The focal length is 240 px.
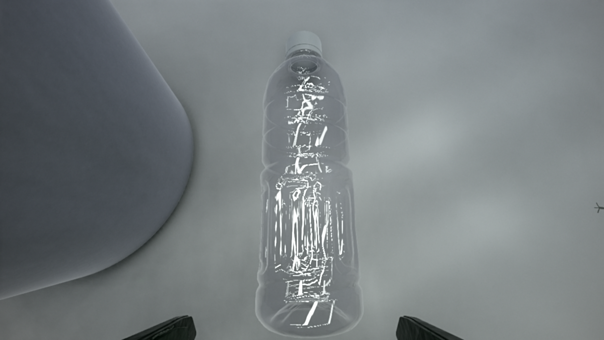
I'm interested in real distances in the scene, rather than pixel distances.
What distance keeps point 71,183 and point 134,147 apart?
34 millimetres

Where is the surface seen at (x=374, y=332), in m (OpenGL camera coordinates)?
(0.053, -0.119, -0.172)

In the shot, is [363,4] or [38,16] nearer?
[38,16]

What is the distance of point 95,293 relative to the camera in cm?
17.9

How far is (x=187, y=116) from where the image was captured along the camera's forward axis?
222 mm

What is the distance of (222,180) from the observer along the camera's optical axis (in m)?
0.204

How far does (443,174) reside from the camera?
206mm

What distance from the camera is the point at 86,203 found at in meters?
0.110

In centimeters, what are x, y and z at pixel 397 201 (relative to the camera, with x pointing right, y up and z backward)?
(8.1, -2.7, -19.9)

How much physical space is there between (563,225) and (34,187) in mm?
332

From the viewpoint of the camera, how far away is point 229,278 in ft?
0.598

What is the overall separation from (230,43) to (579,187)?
1.145 ft

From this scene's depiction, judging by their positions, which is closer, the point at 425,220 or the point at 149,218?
the point at 149,218

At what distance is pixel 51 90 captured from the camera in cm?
8.0

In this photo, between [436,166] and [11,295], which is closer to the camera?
[11,295]

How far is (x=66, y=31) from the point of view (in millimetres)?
84

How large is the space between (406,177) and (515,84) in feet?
0.499
